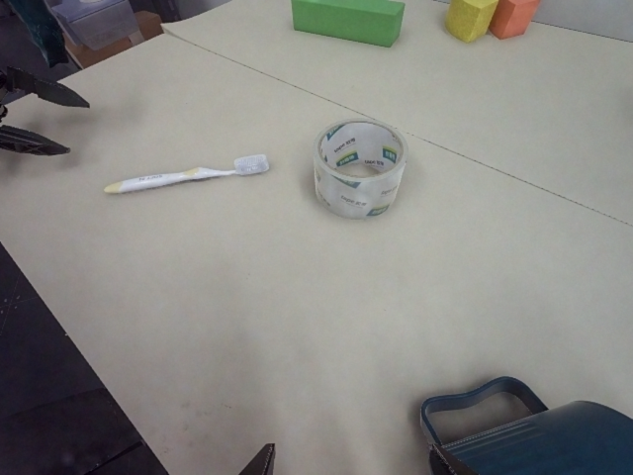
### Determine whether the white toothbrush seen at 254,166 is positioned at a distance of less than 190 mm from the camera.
no

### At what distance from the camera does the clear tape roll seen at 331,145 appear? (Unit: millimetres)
290 mm

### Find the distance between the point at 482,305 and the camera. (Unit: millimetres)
229 mm

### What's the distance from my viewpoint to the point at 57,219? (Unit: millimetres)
298 mm

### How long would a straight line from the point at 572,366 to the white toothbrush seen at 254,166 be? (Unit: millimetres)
332 mm

